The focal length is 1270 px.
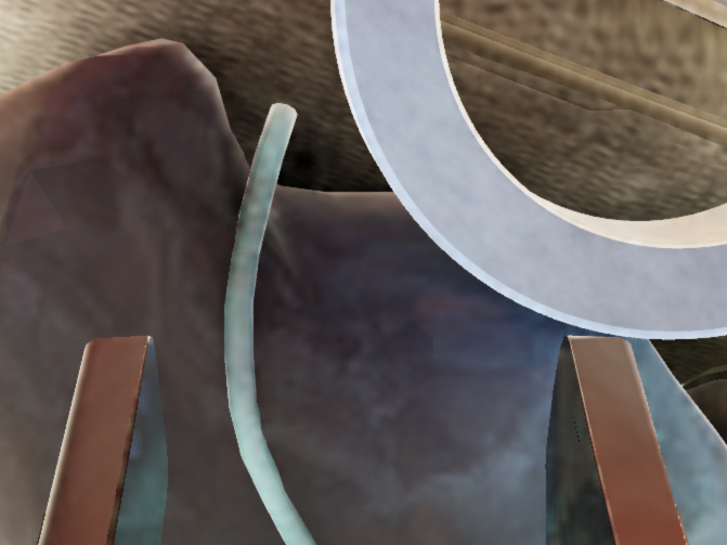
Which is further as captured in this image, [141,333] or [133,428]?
[141,333]

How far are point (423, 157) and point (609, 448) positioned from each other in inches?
3.46

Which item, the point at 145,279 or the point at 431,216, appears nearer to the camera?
the point at 431,216

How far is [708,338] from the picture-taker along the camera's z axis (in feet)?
1.145

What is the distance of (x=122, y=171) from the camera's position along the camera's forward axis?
8.74 inches

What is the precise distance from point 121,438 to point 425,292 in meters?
0.123

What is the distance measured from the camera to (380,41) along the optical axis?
0.189 meters

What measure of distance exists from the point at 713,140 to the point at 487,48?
57 mm

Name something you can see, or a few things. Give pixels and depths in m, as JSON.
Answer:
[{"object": "blue tape", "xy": [497, 232], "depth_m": 0.195}]

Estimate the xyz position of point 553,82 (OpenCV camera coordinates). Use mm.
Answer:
(41, -41, 276)

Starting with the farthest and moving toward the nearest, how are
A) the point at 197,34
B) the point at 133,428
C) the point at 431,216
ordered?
the point at 197,34, the point at 431,216, the point at 133,428

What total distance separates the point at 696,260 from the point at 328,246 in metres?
0.073

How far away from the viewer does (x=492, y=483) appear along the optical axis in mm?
214

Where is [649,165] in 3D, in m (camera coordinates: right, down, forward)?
(0.064, -0.024, 0.287)

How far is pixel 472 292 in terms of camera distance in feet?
0.746

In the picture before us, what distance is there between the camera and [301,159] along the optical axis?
0.966 ft

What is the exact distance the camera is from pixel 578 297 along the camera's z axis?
0.197m

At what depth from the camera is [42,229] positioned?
0.227 m
